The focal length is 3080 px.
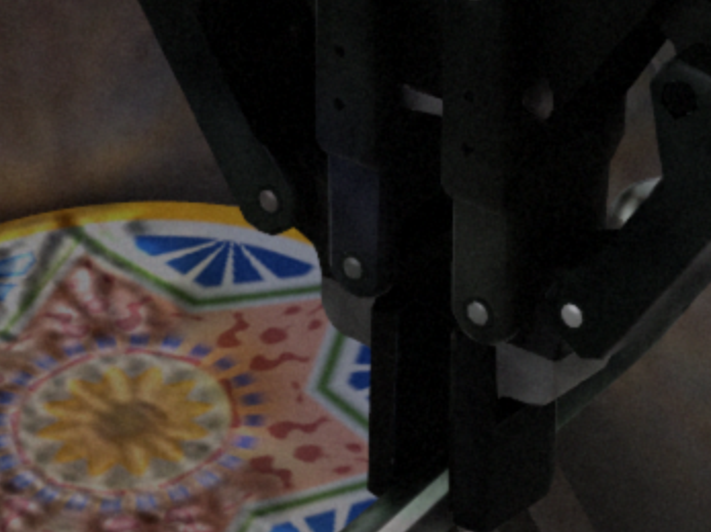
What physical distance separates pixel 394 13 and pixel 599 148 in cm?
3.9

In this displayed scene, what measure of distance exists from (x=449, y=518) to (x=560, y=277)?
57 mm

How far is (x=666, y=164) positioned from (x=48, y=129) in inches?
31.93

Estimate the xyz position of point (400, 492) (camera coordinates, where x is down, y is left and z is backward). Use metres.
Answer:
(0.037, -0.007, -0.507)

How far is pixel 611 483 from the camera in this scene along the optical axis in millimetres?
1098

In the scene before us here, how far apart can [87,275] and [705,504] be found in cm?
31.7

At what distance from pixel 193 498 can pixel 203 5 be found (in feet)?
2.059

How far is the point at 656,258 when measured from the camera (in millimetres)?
454

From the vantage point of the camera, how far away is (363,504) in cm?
110.0

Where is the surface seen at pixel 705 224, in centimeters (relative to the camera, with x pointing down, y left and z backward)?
(-0.6, -5.1, -44.6)

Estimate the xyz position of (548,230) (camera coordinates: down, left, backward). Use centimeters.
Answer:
(-0.6, -3.0, -47.9)

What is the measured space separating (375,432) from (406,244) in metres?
0.034

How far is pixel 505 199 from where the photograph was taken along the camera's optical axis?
467 mm

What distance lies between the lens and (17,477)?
1125mm

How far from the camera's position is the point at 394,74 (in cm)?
48.0

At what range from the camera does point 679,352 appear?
1011 mm

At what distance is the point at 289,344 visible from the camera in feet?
3.874

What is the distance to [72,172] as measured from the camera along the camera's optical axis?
1252 mm
